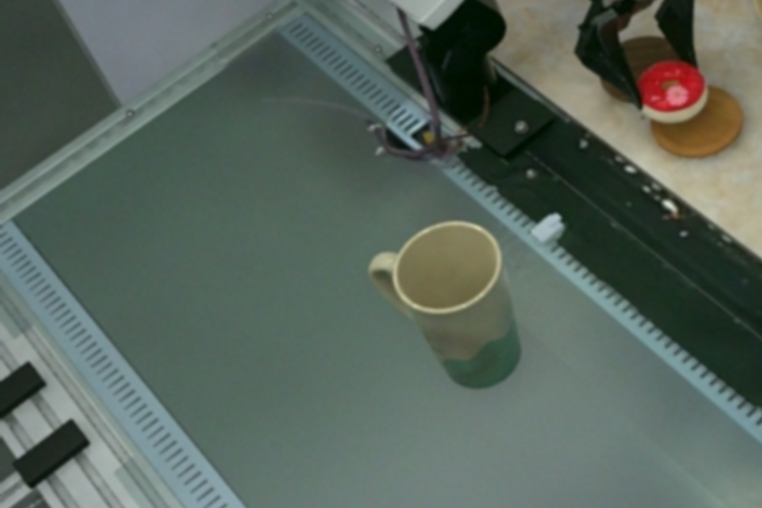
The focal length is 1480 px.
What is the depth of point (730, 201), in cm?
138.0
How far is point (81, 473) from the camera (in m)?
1.329
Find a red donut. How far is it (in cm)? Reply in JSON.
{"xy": [680, 89], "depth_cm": 137.8}
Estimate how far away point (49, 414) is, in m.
1.389
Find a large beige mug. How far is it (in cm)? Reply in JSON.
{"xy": [437, 278], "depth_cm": 128.2}
